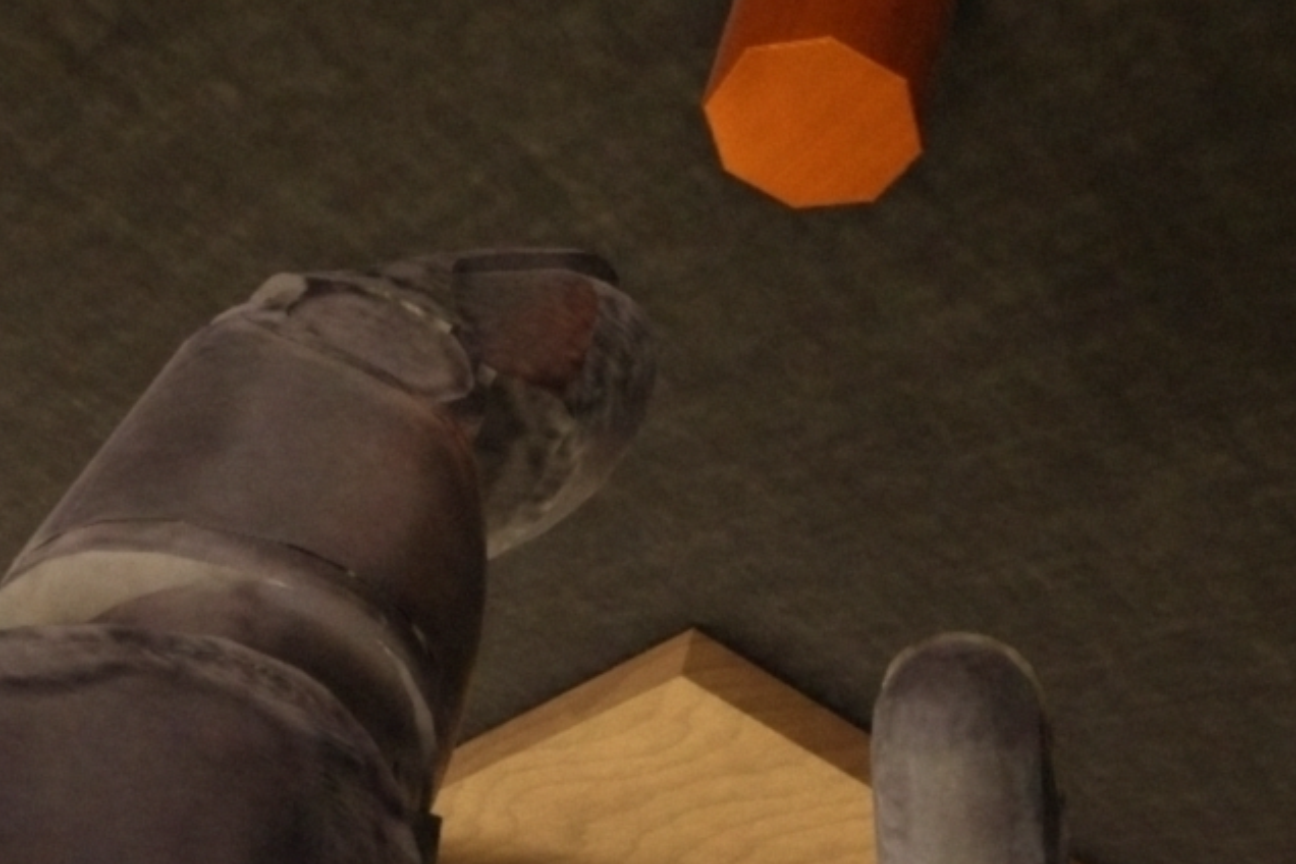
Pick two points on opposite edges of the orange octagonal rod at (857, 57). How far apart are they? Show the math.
Physical size ≈ 1.8 cm
Endpoints: (725, 28), (941, 76)
Size in pixels = √((941 − 725)² + (76 − 28)²) = 221 px
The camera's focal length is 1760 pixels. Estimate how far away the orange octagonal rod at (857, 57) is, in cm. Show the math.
Depth = focal length × physical size / size in pixels = 1760 × 1.8 / 221 = 14.3 cm
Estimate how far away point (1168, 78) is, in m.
0.153
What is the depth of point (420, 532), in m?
0.086
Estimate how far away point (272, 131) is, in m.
0.189
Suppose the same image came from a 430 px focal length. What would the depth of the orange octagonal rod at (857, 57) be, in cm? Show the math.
Depth = focal length × physical size / size in pixels = 430 × 1.8 / 221 = 3.5 cm
